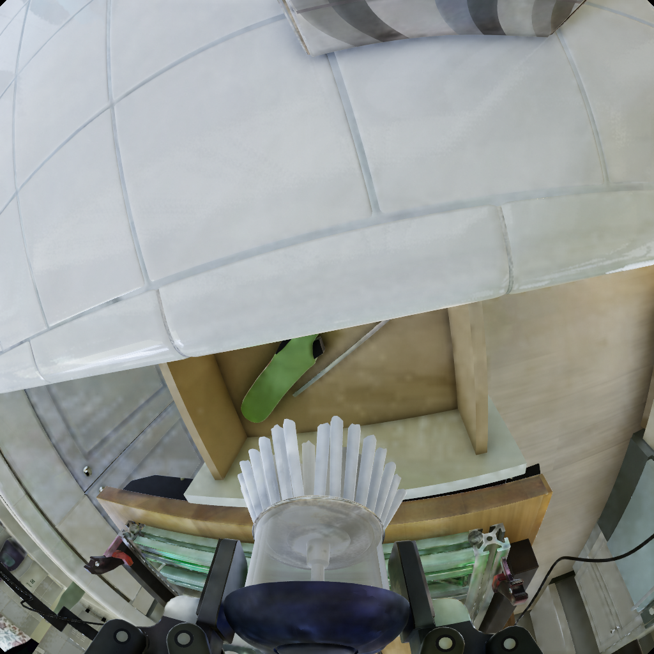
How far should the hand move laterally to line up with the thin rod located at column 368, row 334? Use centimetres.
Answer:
4.3cm right
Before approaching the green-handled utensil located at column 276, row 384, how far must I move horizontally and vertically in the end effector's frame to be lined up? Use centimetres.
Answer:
4.9cm left and 3.7cm down
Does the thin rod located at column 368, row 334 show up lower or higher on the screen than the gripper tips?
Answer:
higher
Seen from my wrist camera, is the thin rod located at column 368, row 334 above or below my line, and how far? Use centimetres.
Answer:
1.6cm up
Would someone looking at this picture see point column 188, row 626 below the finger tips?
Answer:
yes
